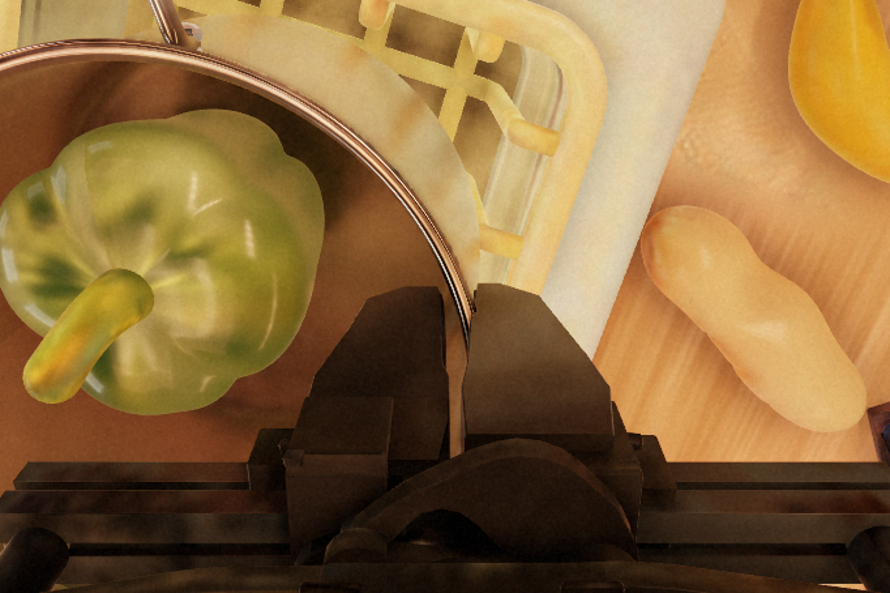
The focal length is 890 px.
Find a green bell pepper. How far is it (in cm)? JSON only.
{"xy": [125, 226], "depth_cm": 12.7}
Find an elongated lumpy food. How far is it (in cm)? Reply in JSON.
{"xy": [760, 333], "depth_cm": 27.7}
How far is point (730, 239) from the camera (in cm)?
27.3
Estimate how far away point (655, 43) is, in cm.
19.3
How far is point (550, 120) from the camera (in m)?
0.20
